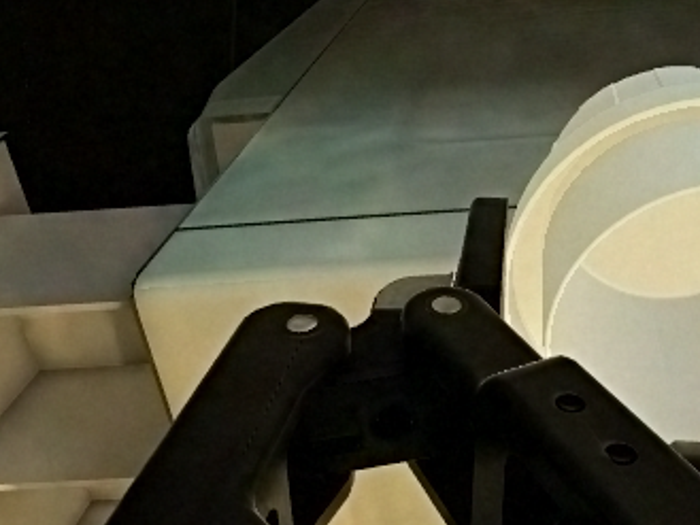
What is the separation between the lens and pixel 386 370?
11.2 cm

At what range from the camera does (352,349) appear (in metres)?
0.117

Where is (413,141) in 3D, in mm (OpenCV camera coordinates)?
(27, -49, 339)

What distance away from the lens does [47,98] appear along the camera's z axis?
1.271 metres

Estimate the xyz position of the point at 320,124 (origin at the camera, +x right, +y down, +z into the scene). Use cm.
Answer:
(-1.1, -6.0, 37.4)

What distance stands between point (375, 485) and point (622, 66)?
23.2 cm

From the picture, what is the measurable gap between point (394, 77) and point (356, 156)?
10.7cm

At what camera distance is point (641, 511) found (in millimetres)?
73

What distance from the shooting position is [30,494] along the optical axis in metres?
0.443

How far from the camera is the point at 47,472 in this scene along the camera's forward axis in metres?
0.379

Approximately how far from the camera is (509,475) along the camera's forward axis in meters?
0.093

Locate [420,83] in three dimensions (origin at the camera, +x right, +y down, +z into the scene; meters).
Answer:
(0.036, -0.088, 0.412)

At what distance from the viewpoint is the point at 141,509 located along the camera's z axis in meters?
0.085

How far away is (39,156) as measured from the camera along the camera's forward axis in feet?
4.694

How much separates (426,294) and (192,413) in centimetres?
3.5
